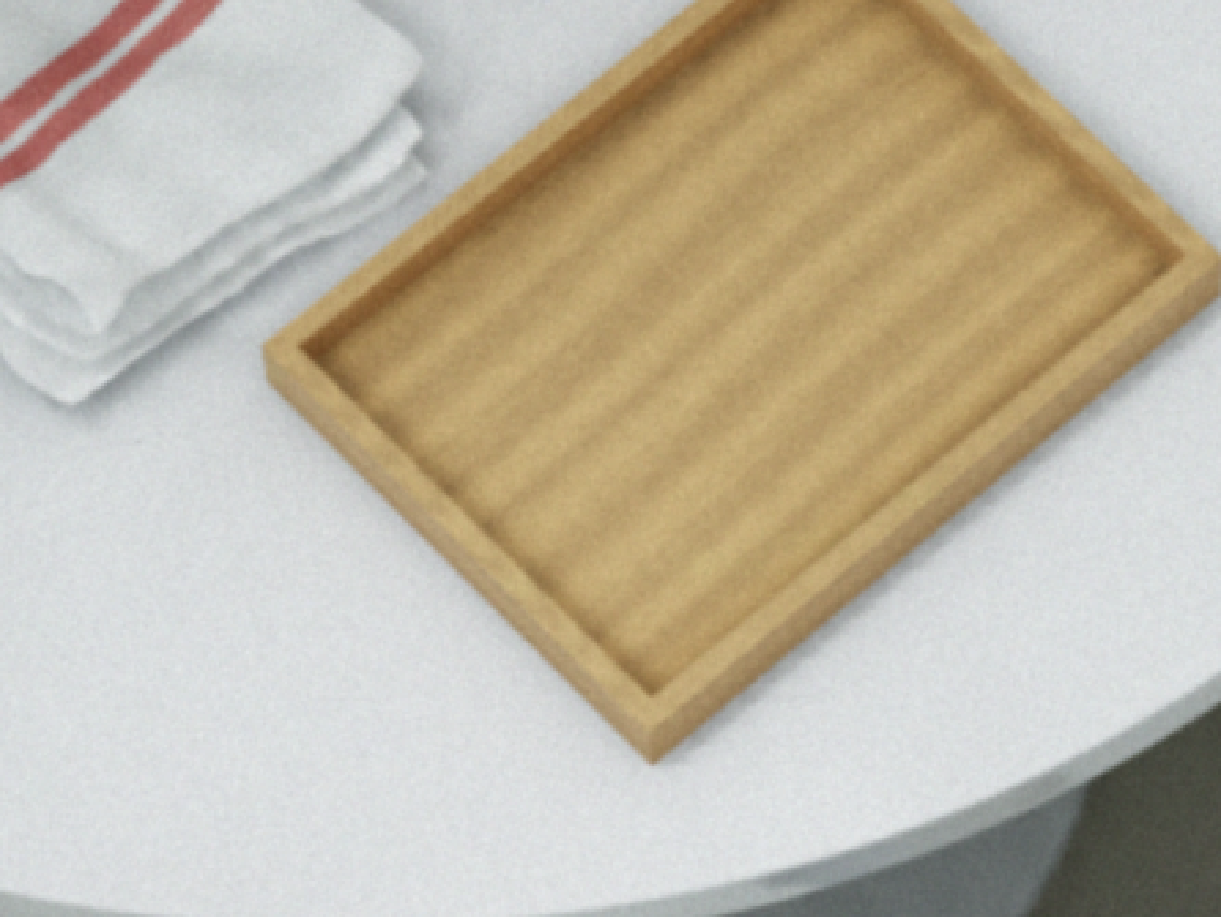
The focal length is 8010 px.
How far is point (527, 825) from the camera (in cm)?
243.7
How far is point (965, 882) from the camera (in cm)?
322.7
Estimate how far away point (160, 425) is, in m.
2.495
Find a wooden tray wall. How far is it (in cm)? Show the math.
Location: (852, 565)
Opposite edges: (635, 745), (1215, 265)
Span in pixels = √((1215 − 635)² + (745 − 265)²) = 753 px
Physical span ≈ 24.1 cm
Distance = focal length × physical span / span in pixels = 8010 × 24.1 / 753 = 256.4 cm
